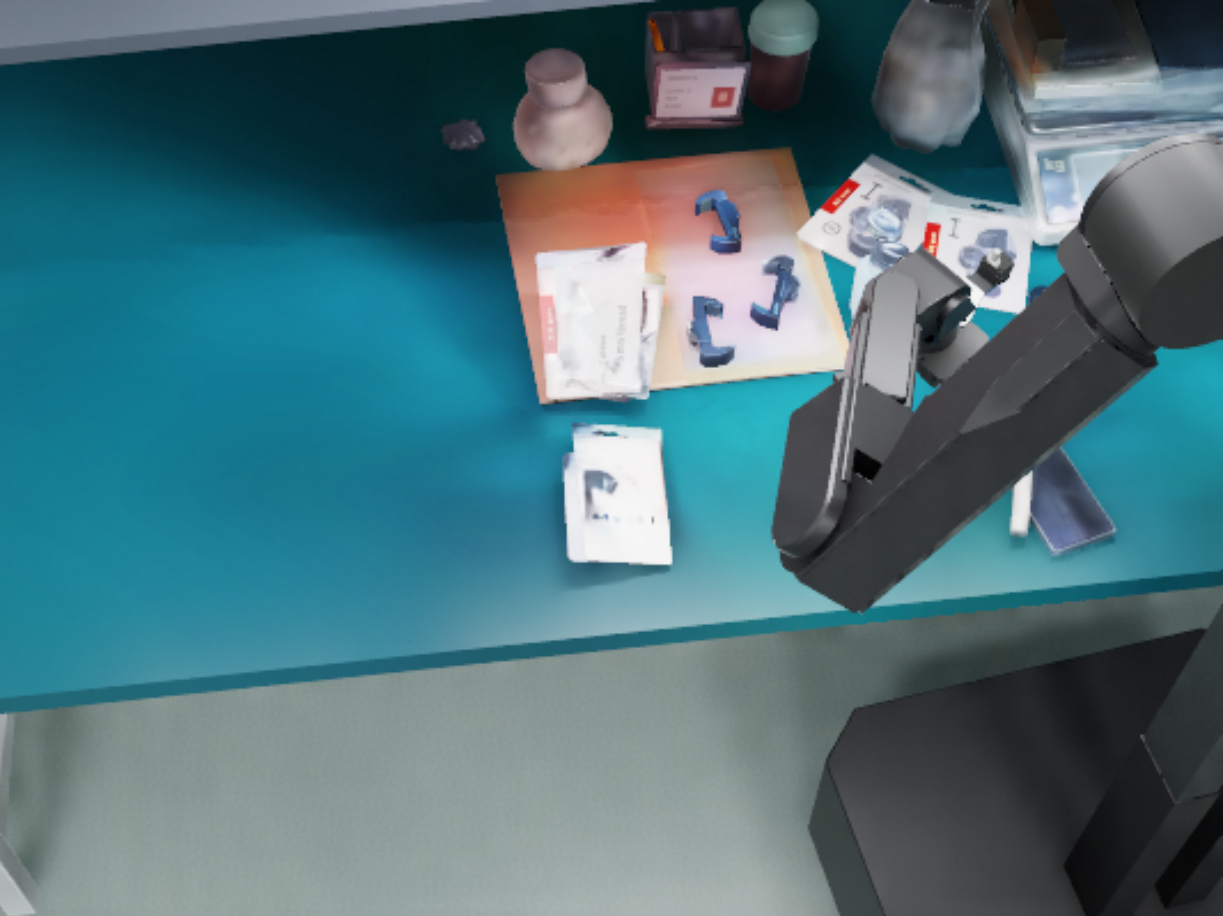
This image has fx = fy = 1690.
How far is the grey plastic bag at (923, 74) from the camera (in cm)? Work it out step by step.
True span ≈ 12.3 cm
Edge pixels: (879, 72), (984, 78)
Span in pixels = √((984 - 879)² + (78 - 72)²) = 105 px
Distance from the camera = focal length · true span / span in pixels = 1690 · 12.3 / 105 = 198.0 cm
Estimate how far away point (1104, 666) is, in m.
2.209
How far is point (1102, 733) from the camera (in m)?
2.155
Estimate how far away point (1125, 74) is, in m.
1.957
